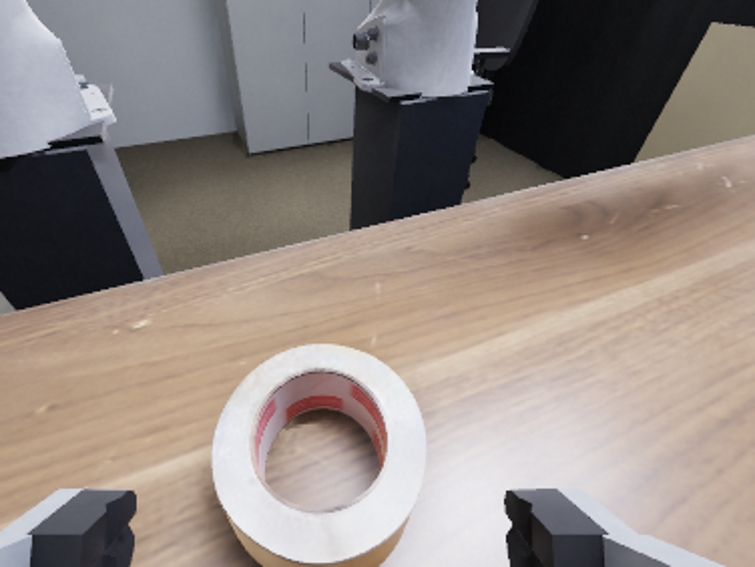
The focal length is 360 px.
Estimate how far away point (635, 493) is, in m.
0.127
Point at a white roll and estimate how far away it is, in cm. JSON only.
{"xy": [380, 399], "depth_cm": 12.4}
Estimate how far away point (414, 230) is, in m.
0.248
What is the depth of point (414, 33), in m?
0.449
